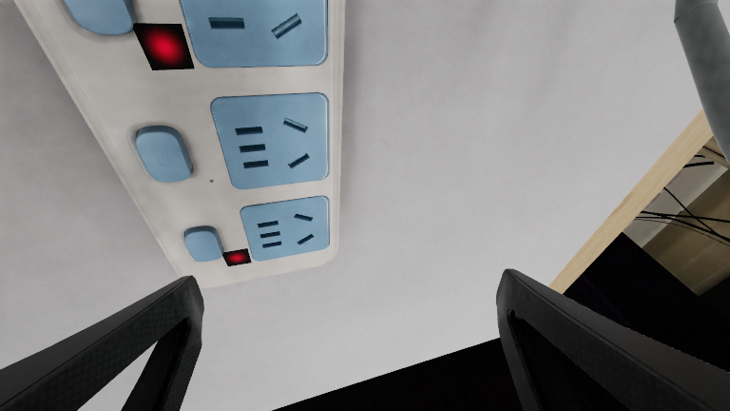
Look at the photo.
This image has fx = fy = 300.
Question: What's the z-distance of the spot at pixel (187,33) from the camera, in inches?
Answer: approx. 2.9 in

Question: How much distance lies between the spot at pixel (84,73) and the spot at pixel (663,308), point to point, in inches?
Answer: approx. 66.3 in

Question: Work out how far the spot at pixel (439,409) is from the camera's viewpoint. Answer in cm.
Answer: approx. 102.0 cm

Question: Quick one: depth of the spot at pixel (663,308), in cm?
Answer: approx. 116.2 cm

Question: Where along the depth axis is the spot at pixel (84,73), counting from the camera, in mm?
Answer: approx. 73 mm

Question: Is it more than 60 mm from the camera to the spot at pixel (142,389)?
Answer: yes

